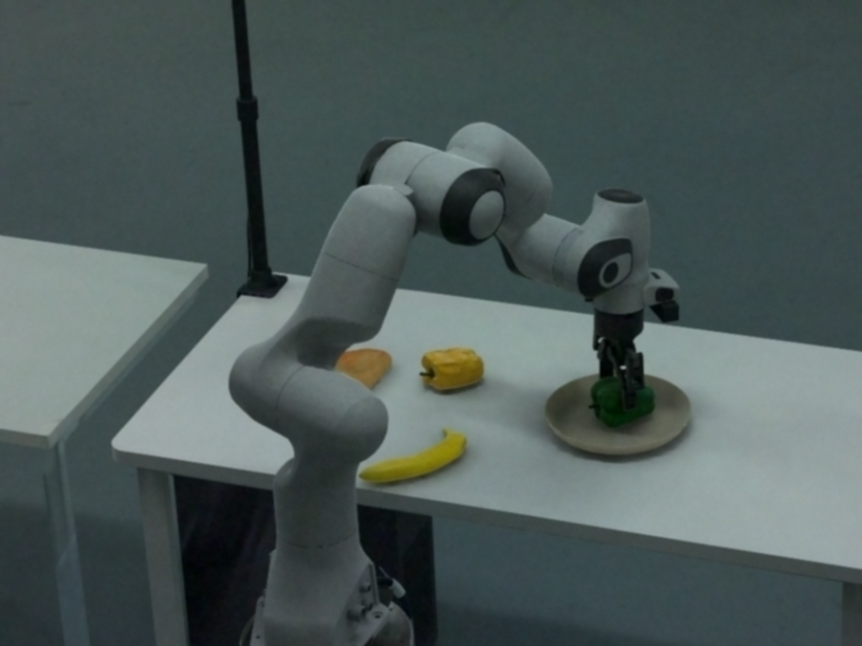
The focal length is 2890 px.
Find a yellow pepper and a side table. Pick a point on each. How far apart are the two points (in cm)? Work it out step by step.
Yellow pepper: pixel (461, 362), depth ≈ 444.3 cm
Side table: pixel (101, 319), depth ≈ 482.6 cm
Offset across the image ≈ 60.9 cm
Depth offset = 482.6 − 444.3 = 38.3 cm
Total distance = √(offset across the image² + depth offset²) = √(60.9² + 38.3²) = 71.9 cm
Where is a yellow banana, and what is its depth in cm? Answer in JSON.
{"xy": [451, 452], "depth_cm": 426.5}
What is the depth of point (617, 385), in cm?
432.6
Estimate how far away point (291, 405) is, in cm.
375.0
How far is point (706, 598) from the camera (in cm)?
537.0
